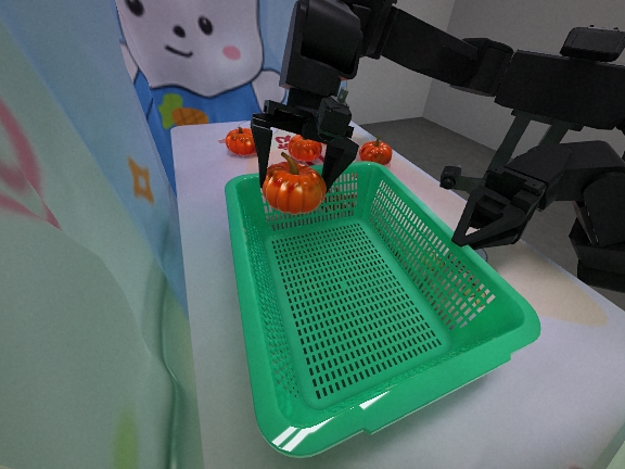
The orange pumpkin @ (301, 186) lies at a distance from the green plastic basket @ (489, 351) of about 251 mm.
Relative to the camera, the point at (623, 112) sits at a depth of 451 mm.
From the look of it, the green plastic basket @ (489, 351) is 193 mm from the camera.
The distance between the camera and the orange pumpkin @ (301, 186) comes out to 306 mm.
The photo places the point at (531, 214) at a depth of 276 mm.
